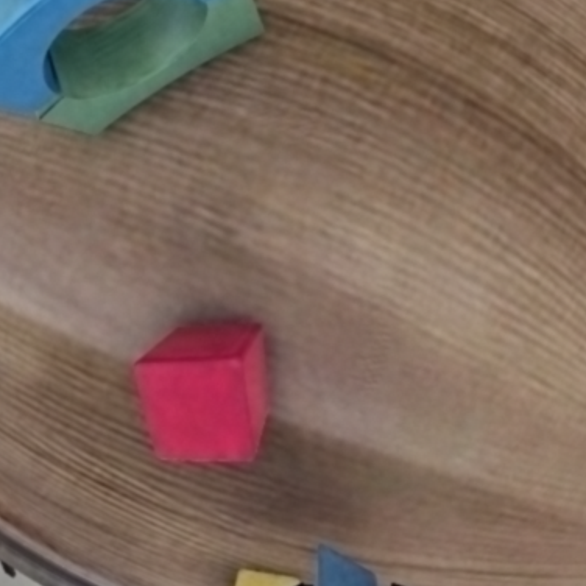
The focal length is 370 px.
### In this photo, does the red cube located at (201,416) lie less than 50mm from the point the shot was taken from?
nope

### In this photo, does the spot at pixel (36,145) lie less than 50mm from the point the shot was taken from?
nope

### In this photo, does the spot at pixel (35,234) lie less than 300mm from the point the shot was taken from?
yep

### In this photo, does the green curved arch block located at (89,66) lie less than 50mm from the point the shot was taken from?
nope

### In this photo, does the spot at pixel (482,516) lie less than 300mm from the point the shot was taken from?
yep

### In this photo, does the spot at pixel (399,533) lie less than 200mm from the point the shot was taken from?
yep

### Where along the depth axis is the spot at pixel (206,315), counting from the camera? (in millimetres) Tell me briefly.
Maybe 114mm.

